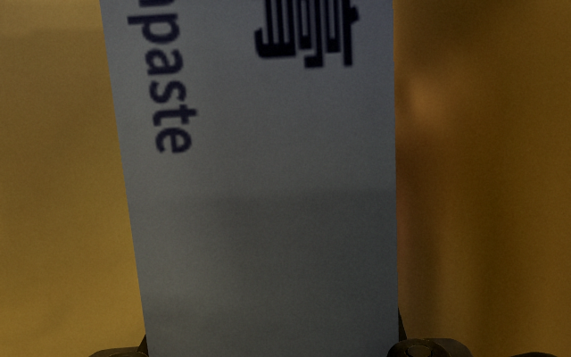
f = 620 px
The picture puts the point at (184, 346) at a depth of 12 centimeters.
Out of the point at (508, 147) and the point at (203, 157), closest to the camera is the point at (203, 157).
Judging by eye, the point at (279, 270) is 12 centimeters from the camera.
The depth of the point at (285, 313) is 12 centimeters.
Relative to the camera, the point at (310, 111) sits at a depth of 11 centimeters.
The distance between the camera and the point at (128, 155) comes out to 11 centimeters.
